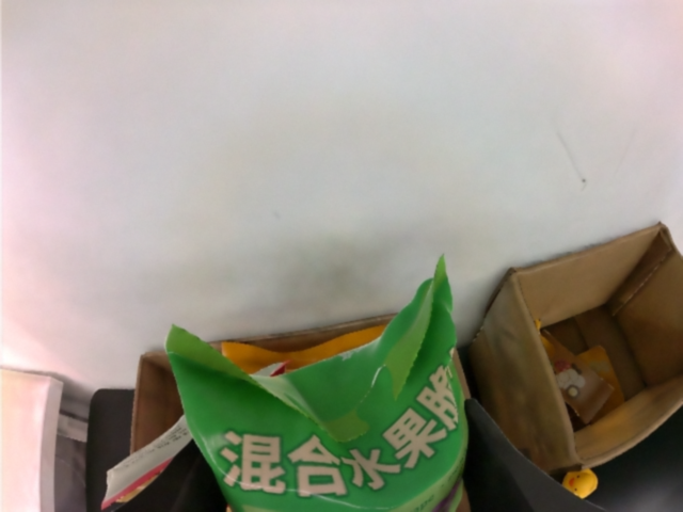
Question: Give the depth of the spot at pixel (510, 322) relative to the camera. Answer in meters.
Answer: 0.222

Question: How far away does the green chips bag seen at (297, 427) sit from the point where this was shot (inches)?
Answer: 2.7

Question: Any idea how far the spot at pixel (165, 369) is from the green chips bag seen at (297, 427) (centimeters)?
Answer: 29.6

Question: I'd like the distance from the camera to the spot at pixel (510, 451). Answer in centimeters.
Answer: 6.8

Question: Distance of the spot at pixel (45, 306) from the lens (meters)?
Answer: 0.184

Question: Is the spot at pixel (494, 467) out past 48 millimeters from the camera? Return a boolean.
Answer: True

